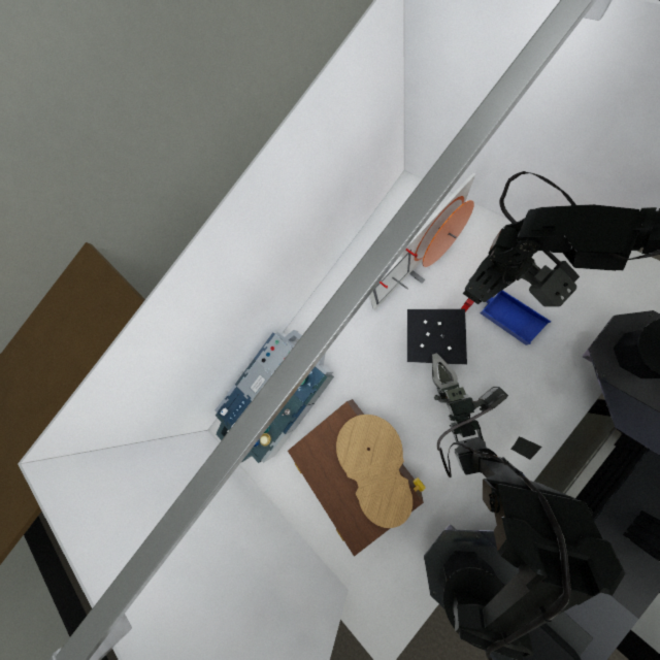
### Camera-to-square plate located at (424, 354) range, in centimetres? Answer in JSON.
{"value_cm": 65.1}

### In three-dimensional space, how far apart are point (291, 194) and the case located at (324, 459), in centimetres? Answer in JSON.
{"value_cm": 64.0}

### how far away is the scoop located at (527, 330) from the camera in this shot
[centimetres] Answer in JSON.
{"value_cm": 68.5}

### Which has the lower depth value, point (330, 65) or the figure-eight board located at (385, 497)? Answer in JSON.
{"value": "point (330, 65)"}

### From the camera, how far is the case located at (324, 459), in centimetres? Answer in JSON.
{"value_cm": 66.8}

### Let me know the depth of point (493, 359). [centimetres] Answer in JSON.
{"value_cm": 69.8}

### what depth is the round plate located at (455, 220) at
[centimetres] Answer in JSON.
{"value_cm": 63.9}

### Taking depth into account, what's the distance between the figure-eight board located at (385, 497) and the scoop located at (527, 330), in centimetres? Answer in JSON.
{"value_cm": 56.6}

